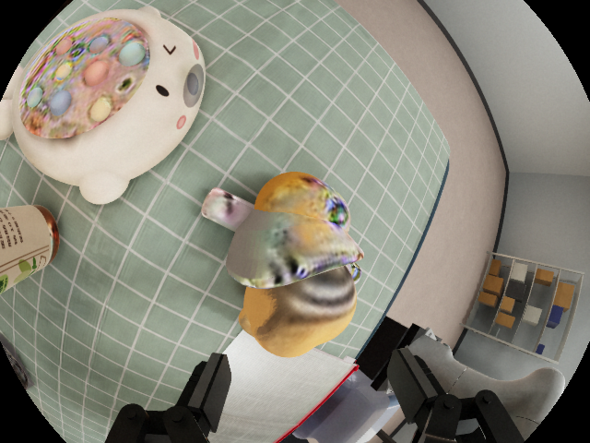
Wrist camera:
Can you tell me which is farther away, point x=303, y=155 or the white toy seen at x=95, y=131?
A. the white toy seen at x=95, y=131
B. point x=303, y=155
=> B.
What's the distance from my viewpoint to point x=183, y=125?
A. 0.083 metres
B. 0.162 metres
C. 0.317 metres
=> B.
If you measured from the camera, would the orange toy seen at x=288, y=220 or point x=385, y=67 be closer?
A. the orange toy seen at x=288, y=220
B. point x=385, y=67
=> A.
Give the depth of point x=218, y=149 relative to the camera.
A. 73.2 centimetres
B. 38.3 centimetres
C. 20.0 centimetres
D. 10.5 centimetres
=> C.
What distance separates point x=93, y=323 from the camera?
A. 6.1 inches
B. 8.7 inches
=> A.
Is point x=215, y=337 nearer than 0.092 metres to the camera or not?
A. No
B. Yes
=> A.
